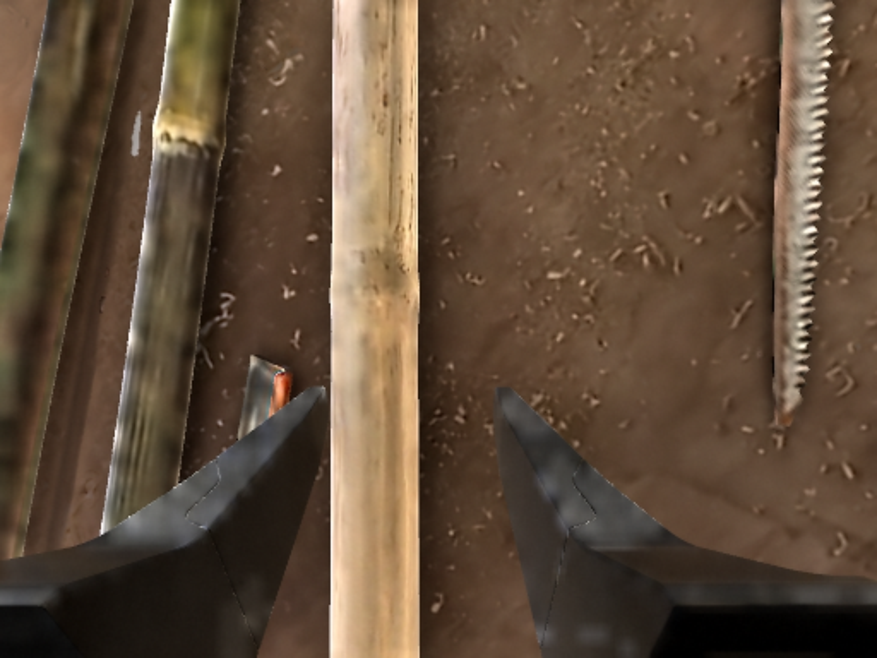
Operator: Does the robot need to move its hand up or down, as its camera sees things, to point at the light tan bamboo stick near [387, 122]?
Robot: up
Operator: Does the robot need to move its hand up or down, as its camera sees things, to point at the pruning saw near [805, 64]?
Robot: up
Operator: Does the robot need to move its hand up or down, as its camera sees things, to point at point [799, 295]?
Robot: up
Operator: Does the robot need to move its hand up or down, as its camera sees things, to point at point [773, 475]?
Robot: down
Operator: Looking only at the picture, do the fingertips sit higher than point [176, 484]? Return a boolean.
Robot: true
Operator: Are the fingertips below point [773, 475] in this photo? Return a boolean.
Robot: false
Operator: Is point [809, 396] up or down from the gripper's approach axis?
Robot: down
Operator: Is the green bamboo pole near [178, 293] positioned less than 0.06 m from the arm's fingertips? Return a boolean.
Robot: false
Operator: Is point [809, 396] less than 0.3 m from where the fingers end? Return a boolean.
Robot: true
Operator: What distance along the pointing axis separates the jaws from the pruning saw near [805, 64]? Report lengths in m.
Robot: 0.086 m
